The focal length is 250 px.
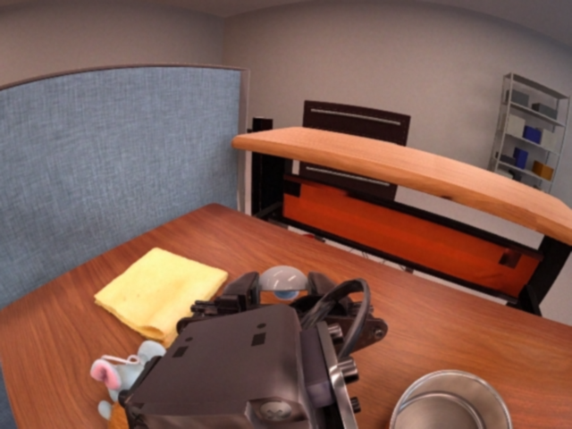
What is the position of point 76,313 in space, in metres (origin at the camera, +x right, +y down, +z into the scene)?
(-0.207, 0.097, 0.168)

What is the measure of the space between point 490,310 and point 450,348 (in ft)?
0.300

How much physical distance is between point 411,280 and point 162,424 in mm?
289

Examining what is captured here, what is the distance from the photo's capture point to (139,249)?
0.274m

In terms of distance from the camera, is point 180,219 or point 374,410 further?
point 180,219

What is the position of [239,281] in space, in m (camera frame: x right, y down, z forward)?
(-0.028, 0.040, 0.144)

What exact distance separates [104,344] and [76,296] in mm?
81

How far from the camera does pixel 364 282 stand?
69 millimetres

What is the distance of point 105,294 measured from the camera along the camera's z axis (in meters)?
0.192

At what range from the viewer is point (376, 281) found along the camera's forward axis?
253 mm

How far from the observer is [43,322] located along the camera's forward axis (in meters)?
0.144

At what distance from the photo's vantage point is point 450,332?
7.20 inches

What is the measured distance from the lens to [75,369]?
0.390 ft

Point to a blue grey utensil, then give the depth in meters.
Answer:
(293, 280), 0.145 meters

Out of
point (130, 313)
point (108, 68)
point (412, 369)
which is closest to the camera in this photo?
point (412, 369)

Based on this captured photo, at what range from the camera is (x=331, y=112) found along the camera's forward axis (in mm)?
1420

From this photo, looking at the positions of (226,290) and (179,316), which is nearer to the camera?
(226,290)

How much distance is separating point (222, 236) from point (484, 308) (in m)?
0.342
